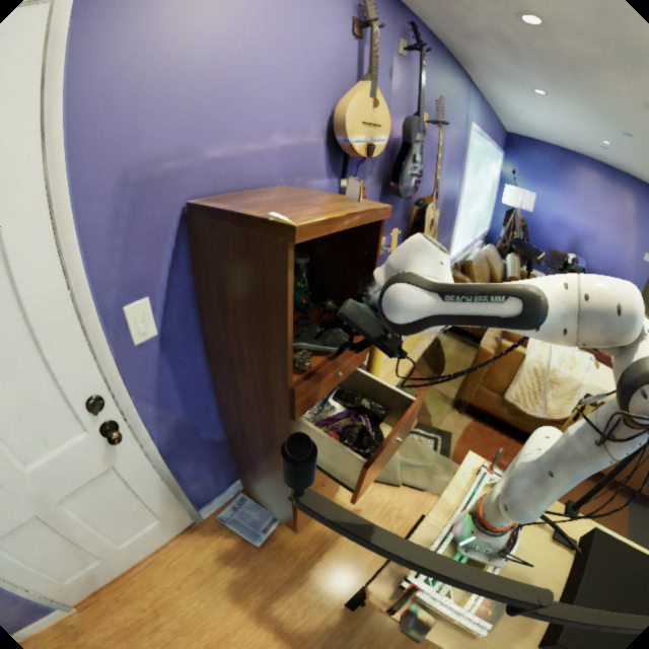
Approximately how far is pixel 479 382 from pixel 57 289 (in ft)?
6.936

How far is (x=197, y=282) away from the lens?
812mm

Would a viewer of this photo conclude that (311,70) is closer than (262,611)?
Yes

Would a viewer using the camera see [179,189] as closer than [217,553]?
Yes

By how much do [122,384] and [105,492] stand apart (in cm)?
49.3

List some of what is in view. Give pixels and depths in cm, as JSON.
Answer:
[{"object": "wooden drawer", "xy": [302, 404], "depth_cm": 77.4}]

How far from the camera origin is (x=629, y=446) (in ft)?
0.928

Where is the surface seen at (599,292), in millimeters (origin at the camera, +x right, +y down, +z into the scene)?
(365, -42, 286)

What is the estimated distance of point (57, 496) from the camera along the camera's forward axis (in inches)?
23.82

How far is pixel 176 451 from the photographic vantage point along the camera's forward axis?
1020 millimetres

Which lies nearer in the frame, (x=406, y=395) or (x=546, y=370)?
(x=406, y=395)

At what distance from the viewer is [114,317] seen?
665mm

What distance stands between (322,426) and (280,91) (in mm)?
1111

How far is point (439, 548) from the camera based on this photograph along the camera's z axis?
2.118ft

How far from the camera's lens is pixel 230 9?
0.480 m

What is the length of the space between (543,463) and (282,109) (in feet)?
3.776

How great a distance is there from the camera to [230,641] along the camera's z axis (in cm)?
77.4

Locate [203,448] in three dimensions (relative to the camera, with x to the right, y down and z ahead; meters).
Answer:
(-0.510, 0.523, 1.142)
